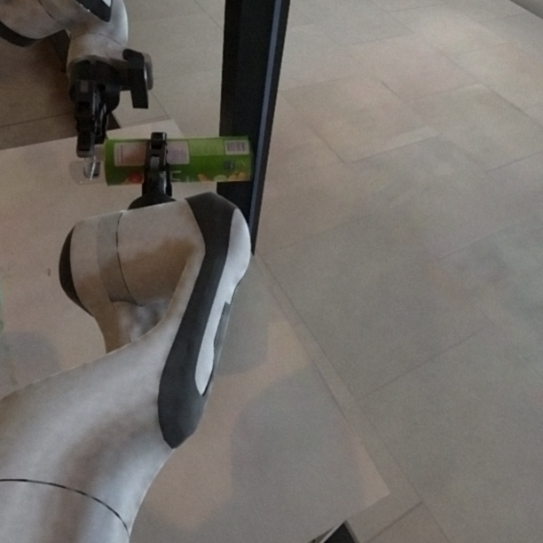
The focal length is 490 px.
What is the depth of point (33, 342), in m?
0.674
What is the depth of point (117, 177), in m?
0.684
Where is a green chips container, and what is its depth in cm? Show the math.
Pixel: (185, 152)
Endpoints: (209, 136), (211, 181)
Size in the image = √((211 - 209)² + (181 - 136)²) = 45 px
True size ≈ 6.6 cm
Depth = focal length · true size / size in the image = 490 · 6.6 / 45 = 71.9 cm
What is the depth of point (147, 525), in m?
0.547
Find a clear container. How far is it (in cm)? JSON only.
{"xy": [81, 169], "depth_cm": 68.8}
